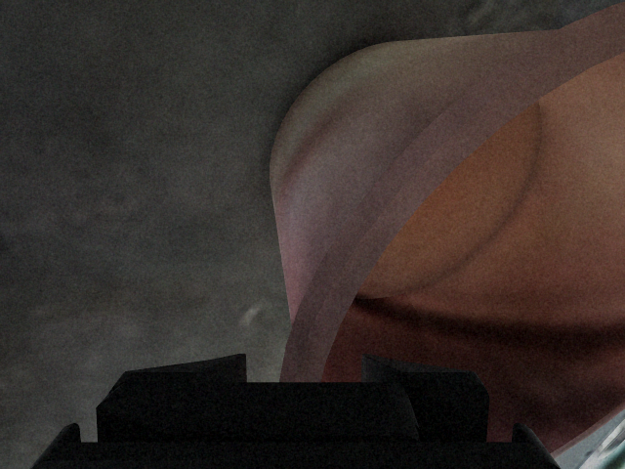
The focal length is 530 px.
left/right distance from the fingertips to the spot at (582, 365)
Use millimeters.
right by 166 mm

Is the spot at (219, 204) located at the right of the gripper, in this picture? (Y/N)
N

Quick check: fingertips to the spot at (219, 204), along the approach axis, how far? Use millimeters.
about 153 mm

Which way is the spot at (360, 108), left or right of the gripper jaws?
right

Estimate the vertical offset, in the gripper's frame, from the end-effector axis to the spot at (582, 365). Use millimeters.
down by 51 mm

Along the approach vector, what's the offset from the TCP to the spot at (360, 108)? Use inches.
about 1.9 in

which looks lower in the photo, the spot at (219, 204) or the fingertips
the fingertips

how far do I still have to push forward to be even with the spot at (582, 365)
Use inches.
about 4.2 in

